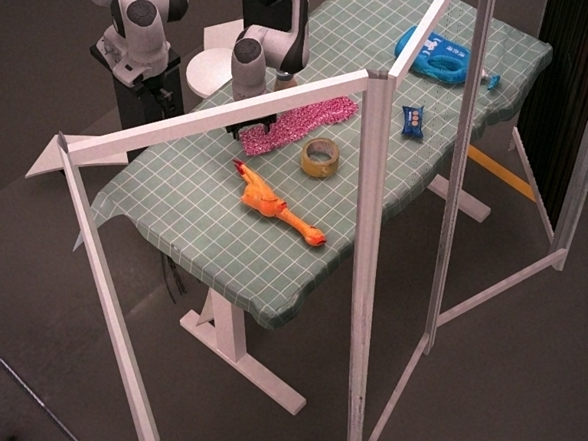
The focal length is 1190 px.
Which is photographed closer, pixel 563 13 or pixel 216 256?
pixel 216 256

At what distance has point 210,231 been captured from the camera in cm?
306.5

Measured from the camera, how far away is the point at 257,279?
297.7 cm

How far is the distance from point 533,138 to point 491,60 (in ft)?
1.792

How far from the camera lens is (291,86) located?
3249mm

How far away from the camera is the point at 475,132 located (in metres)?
3.284

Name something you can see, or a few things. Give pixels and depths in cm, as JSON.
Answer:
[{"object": "orange rubber chicken", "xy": [267, 204], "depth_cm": 305.1}, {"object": "yellow tape roll", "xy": [316, 167], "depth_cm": 313.2}, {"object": "pink card", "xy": [254, 140], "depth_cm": 322.6}, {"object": "pink cards", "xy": [308, 127], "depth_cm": 326.1}, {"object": "blue snack packet", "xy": [414, 125], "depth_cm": 323.2}]

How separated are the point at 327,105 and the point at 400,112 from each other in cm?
20.3

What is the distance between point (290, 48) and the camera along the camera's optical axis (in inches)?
117.17

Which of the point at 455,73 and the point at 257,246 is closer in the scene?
the point at 257,246

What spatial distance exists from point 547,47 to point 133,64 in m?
1.290

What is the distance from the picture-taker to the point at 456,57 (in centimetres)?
333.5

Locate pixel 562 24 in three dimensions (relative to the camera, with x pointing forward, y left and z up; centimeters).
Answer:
(347.2, -78.5, 57.2)

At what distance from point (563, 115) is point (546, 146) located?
218mm

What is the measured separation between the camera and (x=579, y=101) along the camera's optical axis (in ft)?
11.114

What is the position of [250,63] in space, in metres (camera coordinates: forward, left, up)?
(2.922, 0.106, 0.385)

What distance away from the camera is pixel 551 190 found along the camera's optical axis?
12.312ft
